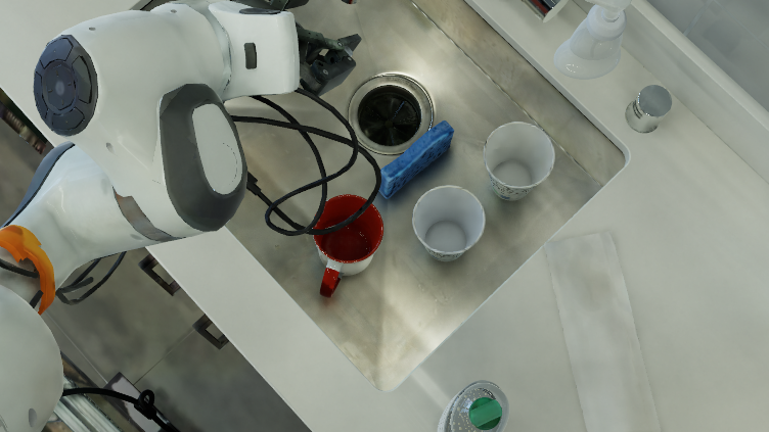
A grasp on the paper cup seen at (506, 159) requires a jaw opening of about 0.1 metres.
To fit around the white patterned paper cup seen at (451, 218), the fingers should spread 0.1 metres.
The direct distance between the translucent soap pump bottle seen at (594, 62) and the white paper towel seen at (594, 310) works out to 0.3 metres.
